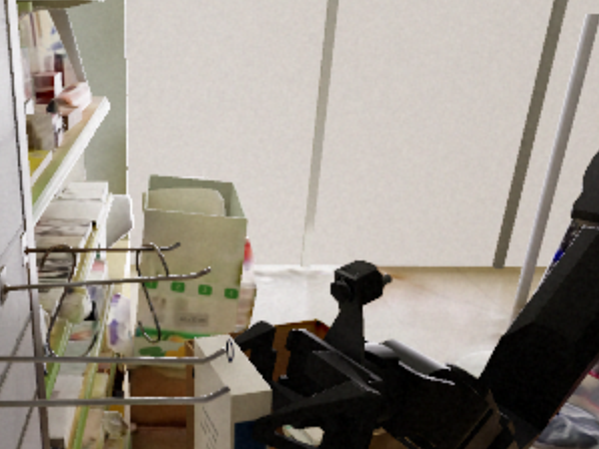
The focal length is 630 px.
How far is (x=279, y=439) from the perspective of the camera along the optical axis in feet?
1.425

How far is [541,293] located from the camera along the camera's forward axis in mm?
821

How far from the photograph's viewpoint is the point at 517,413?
0.836m

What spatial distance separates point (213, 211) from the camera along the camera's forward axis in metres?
2.201

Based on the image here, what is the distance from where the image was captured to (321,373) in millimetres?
491
